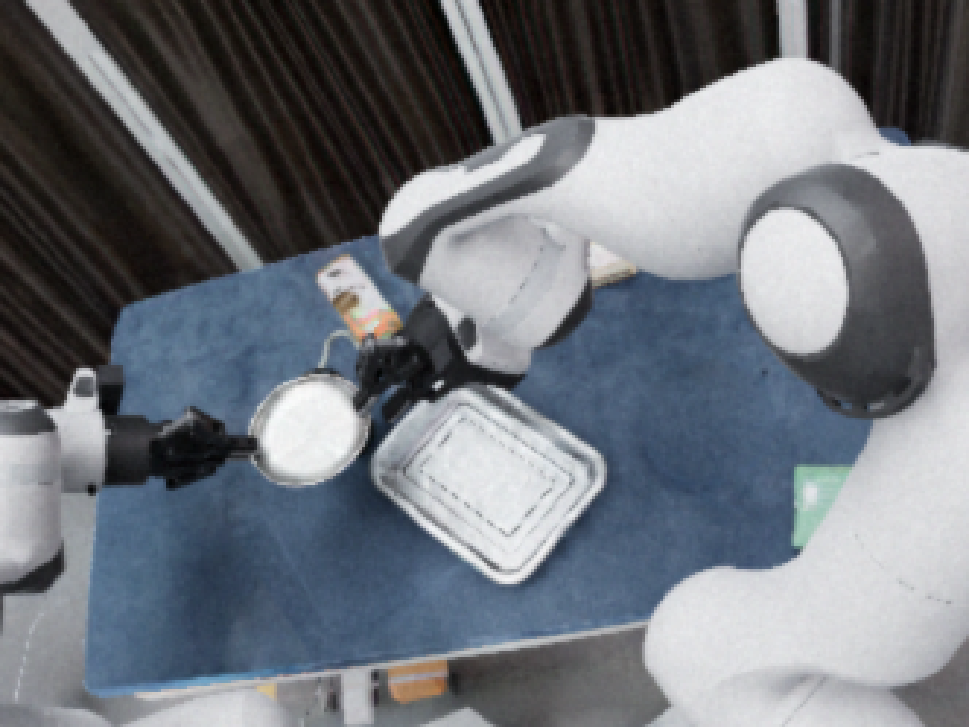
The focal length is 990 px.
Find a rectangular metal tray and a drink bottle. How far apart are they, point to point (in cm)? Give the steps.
Rectangular metal tray: at (453, 486), depth ~ 116.8 cm
Drink bottle: at (345, 270), depth ~ 127.8 cm
Offset across the image ~ 31.4 cm
Depth offset = 127.8 - 116.8 = 11.0 cm
Straight-line distance = sqrt(offset across the image**2 + depth offset**2) = sqrt(31.4**2 + 11.0**2) = 33.3 cm
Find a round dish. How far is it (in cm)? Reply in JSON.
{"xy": [319, 413], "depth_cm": 108.3}
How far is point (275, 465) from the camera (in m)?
1.069
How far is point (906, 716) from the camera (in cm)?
56.5
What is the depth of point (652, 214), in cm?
55.2
